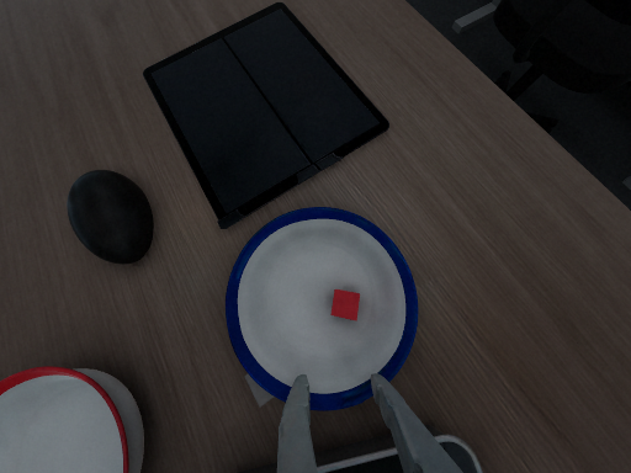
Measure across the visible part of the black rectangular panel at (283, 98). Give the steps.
Physical size ~ 21.4 cm
Endpoints: (182, 150), (342, 69)
Size in pixels = sqrt((342 - 182)**2 + (150 - 69)**2) = 179 px
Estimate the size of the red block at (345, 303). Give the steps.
Physical size ~ 2.0 cm
Endpoints: (343, 317), (347, 290)
Size in pixels = sqrt((347 - 343)**2 + (317 - 290)**2) = 27 px
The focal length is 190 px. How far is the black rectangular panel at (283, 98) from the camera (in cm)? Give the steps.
Distance from the camera = focal length * physical size / size in pixels = 190 * 21.4 / 179 = 22.7 cm
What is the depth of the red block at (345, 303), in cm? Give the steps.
Distance from the camera = focal length * physical size / size in pixels = 190 * 2.0 / 27 = 14.1 cm
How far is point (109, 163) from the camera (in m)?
0.216
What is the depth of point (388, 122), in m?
0.210
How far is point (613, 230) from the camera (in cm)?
17.5
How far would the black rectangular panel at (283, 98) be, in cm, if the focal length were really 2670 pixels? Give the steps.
Distance from the camera = focal length * physical size / size in pixels = 2670 * 21.4 / 179 = 319.2 cm
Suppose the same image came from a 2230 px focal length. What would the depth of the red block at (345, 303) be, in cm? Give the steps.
Distance from the camera = focal length * physical size / size in pixels = 2230 * 2.0 / 27 = 165.2 cm
